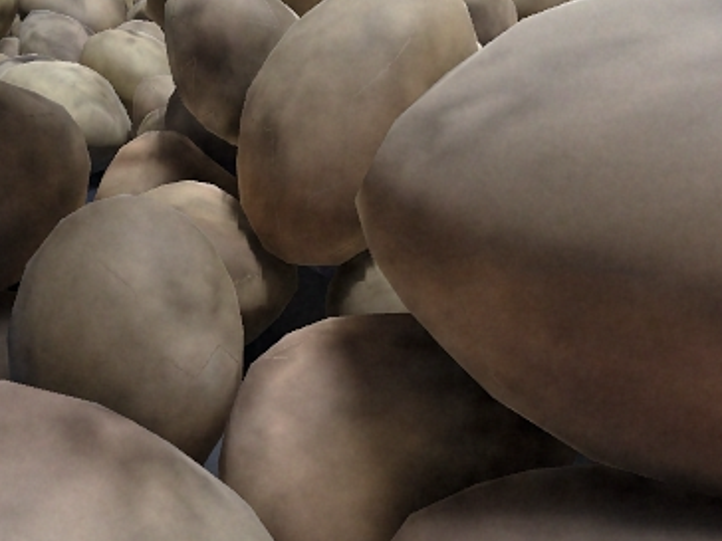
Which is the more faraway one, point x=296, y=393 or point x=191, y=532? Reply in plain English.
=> Checking point x=296, y=393 against point x=191, y=532, the farther from the camera turns out to be point x=296, y=393.
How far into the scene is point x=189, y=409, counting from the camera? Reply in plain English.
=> The range from the camera to point x=189, y=409 is 6.3 cm.
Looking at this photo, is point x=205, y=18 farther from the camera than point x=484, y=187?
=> yes
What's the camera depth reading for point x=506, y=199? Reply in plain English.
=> Point x=506, y=199 lies at roughly 4.3 cm from the camera.
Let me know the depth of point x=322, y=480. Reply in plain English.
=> Seen from the camera, point x=322, y=480 lies at a depth of 6.0 cm.
